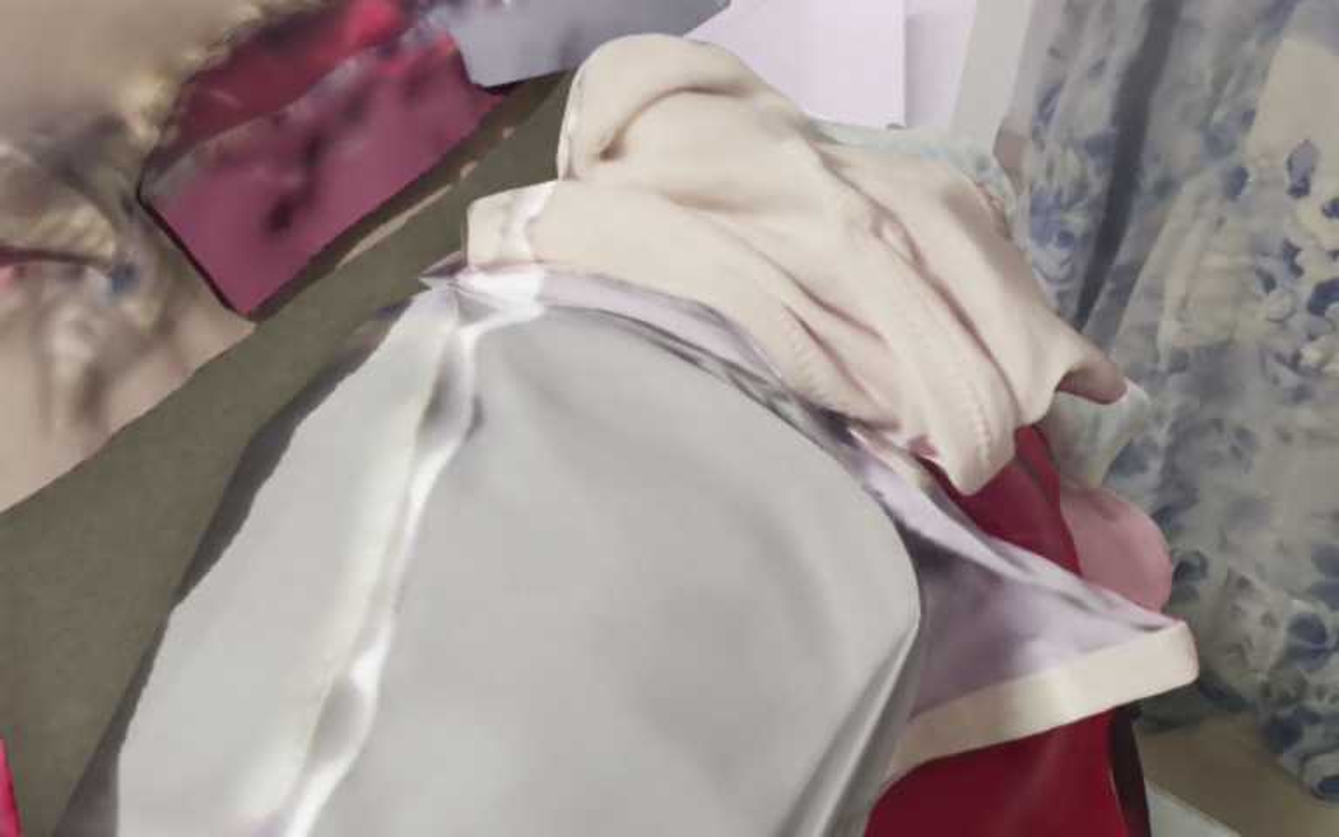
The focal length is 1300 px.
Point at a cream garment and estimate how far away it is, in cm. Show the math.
Position in the image: (923, 347)
Edges: (559, 139), (1119, 399)
Span in pixels = √((1119 − 559)² + (399 − 139)²) = 617 px
True span ≈ 13.5 cm
Distance = focal length × true span ÷ span in pixels = 1300 × 13.5 ÷ 617 = 28.4 cm
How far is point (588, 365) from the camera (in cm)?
24.1
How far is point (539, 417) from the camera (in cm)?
22.9
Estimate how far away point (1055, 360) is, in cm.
27.2
